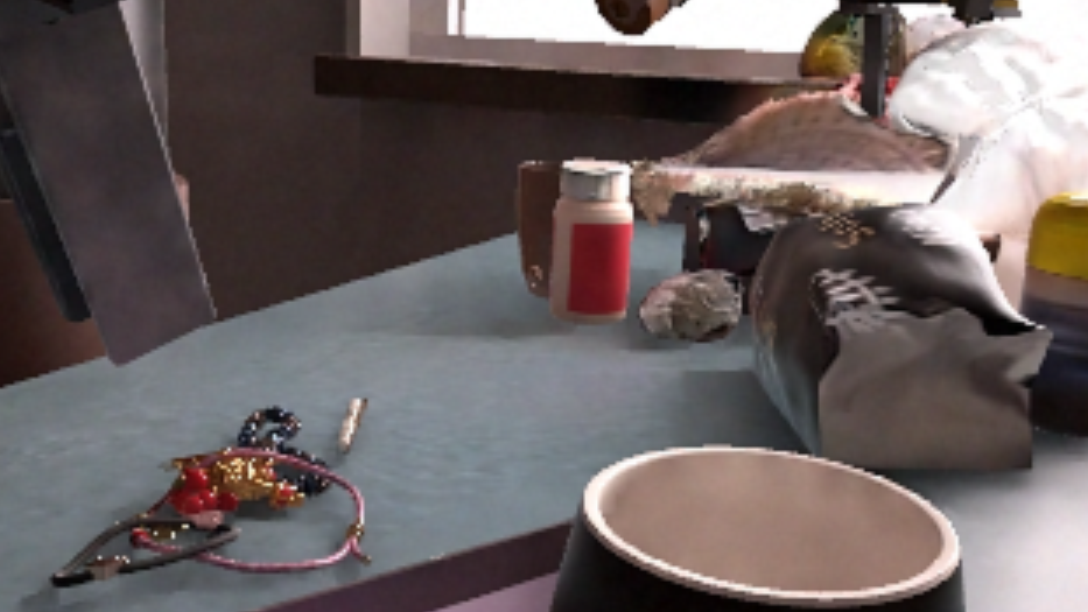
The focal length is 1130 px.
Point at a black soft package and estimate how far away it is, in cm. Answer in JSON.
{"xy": [897, 386], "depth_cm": 46.6}
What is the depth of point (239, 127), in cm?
138.6
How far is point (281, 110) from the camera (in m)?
1.351
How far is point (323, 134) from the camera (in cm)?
133.1
